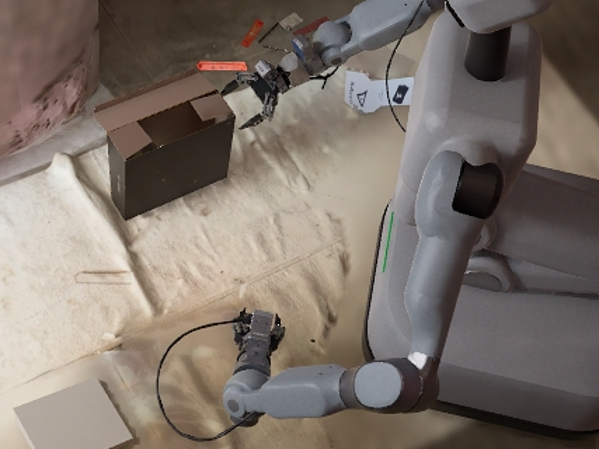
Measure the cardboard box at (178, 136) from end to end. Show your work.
True size ≈ 30.6 cm
Opposite edges: (109, 163), (235, 115)
Apparent size = √((235 - 109)² + (163 - 115)²) = 135 px
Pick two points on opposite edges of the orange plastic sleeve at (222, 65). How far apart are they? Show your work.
True size ≈ 12.5 cm
Opposite edges: (197, 65), (245, 65)
Apparent size = 245 - 197 = 48 px
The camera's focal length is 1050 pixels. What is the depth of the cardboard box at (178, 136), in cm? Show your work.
Depth = focal length × true size / apparent size = 1050 × 30.6 / 135 = 238.0 cm
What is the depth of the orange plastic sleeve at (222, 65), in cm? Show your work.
Depth = focal length × true size / apparent size = 1050 × 12.5 / 48 = 273.4 cm
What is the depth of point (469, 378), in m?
2.140
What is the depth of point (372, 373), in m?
1.749
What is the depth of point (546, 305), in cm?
219.1
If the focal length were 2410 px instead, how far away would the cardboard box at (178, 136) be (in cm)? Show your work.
Depth = focal length × true size / apparent size = 2410 × 30.6 / 135 = 546.3 cm
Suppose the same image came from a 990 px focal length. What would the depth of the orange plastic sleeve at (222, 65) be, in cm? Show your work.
Depth = focal length × true size / apparent size = 990 × 12.5 / 48 = 257.8 cm
